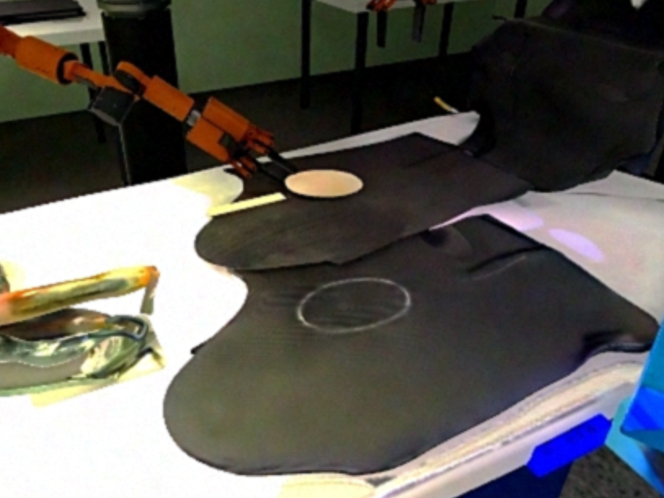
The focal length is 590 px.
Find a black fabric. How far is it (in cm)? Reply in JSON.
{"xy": [260, 404], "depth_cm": 66.6}
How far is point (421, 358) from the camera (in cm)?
72.6
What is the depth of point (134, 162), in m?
1.47
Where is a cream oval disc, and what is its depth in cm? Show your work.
Location: (304, 186)
Edge pixels: (285, 182), (361, 182)
Size in pixels = 361 - 285 = 76 px
Physical size: about 15.0 cm
Distance from the camera = focal length * physical size / size in pixels = 590 * 15.0 / 76 = 116.4 cm
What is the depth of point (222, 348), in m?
0.74
